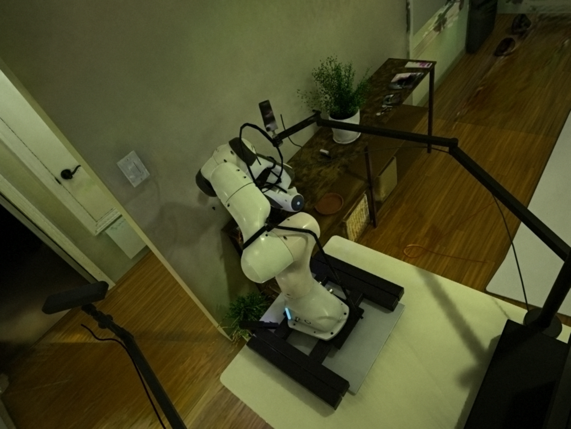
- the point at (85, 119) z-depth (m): 1.2
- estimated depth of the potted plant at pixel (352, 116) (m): 2.0
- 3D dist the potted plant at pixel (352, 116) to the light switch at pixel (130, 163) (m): 1.2
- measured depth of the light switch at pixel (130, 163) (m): 1.4
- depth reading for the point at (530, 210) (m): 2.3
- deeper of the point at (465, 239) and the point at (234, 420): point at (465, 239)
